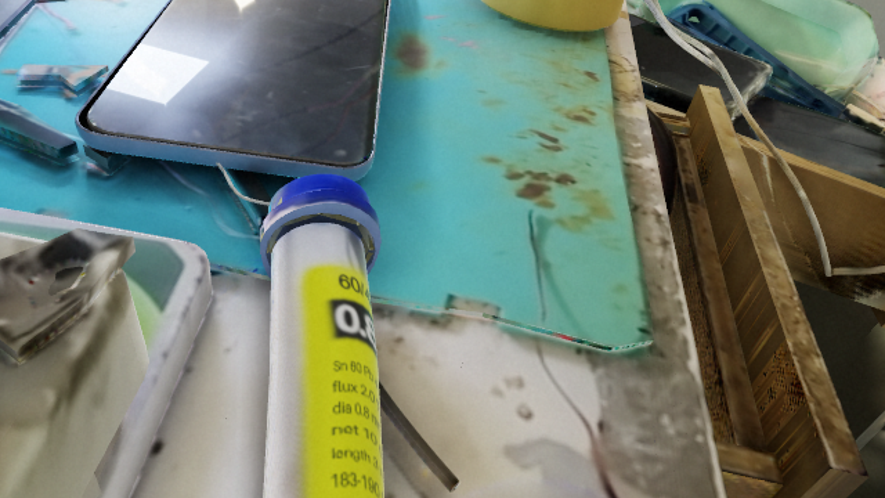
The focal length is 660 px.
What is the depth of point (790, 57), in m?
0.56
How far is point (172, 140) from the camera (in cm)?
16.7
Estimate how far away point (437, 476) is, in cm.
11.9
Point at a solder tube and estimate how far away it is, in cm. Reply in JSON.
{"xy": [325, 453], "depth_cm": 10.2}
